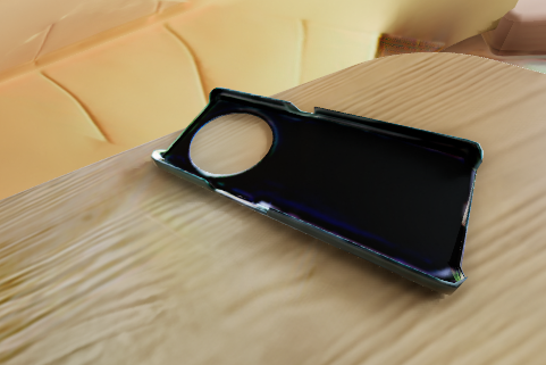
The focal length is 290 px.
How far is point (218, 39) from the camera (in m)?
0.485
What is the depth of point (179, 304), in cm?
12.7
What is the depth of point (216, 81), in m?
0.531
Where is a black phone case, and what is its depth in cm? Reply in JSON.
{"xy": [351, 191], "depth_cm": 14.5}
